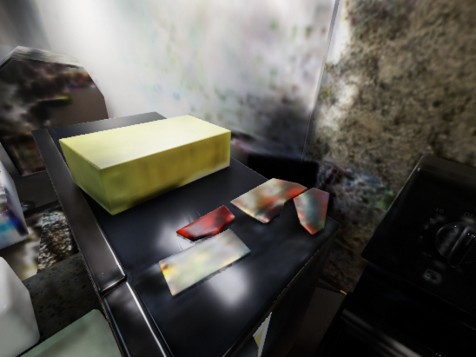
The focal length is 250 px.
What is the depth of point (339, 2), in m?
0.342
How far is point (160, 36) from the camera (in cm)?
57.1
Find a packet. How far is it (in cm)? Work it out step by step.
Position in the image: (193, 267)
Endpoints: (165, 279), (241, 241)
Span in pixels = √((241 − 165)² + (279 − 241)²) = 85 px
Actual span ≈ 7.3 cm
Depth = focal length × actual span / span in pixels = 250 × 7.3 / 85 = 21.5 cm
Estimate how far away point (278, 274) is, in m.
0.211
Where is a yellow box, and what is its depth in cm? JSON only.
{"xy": [134, 155], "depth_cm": 24.6}
